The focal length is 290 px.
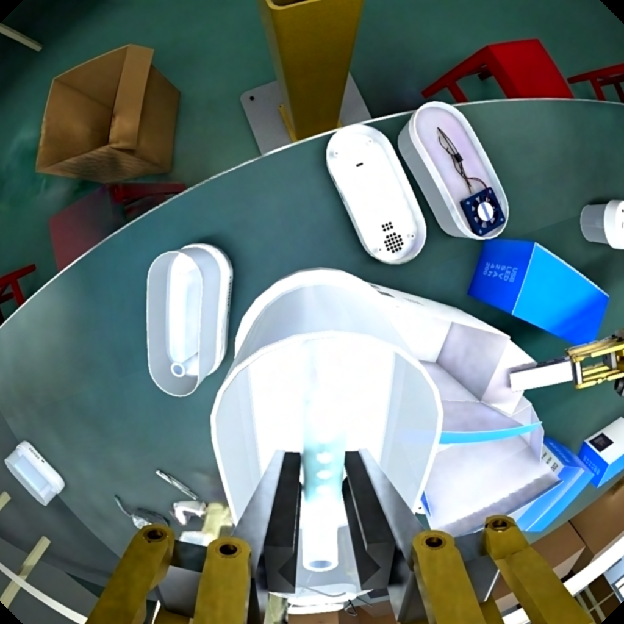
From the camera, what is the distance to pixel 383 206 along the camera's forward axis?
34.9 centimetres

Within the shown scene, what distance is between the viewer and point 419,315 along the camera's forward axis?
0.368 meters

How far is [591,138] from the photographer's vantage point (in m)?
0.297

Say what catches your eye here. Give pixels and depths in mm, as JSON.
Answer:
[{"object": "blue white box", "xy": [517, 269], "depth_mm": 276}, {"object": "white vented cover", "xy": [387, 216], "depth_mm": 352}, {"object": "open carton", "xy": [125, 101], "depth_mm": 587}, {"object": "white housing", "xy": [428, 160], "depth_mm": 270}]

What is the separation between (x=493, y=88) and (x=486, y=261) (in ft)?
4.122

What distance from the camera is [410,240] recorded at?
1.178 feet

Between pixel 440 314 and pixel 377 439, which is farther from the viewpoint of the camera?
pixel 440 314

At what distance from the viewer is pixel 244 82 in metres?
0.921

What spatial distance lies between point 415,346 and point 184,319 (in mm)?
297

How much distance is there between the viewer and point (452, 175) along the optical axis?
0.281 m

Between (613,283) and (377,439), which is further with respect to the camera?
(613,283)

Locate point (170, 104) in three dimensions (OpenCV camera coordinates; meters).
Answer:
(-0.567, -0.832, 0.872)

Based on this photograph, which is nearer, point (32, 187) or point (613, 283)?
point (613, 283)

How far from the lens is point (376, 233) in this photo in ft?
1.174

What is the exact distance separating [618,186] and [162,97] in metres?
1.400

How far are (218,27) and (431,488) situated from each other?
172.6cm

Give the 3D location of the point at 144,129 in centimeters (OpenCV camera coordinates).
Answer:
(-57.5, -62.8, 75.2)

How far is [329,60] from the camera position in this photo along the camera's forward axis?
0.456 m
